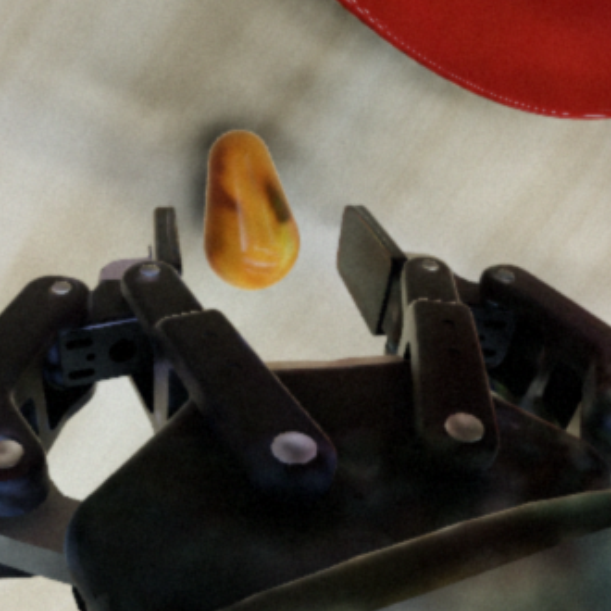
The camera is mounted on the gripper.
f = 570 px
Relative to the camera, the surface at (213, 524) sits at a depth of 0.070 m.
The estimated depth of the surface at (21, 252) from the camera is 0.168 m.
As far as I can tell, the orange toy food at (245, 208) is 0.152 m from the camera.
As the crow flies, the orange toy food at (245, 208) to the surface at (213, 524) is 0.099 m.
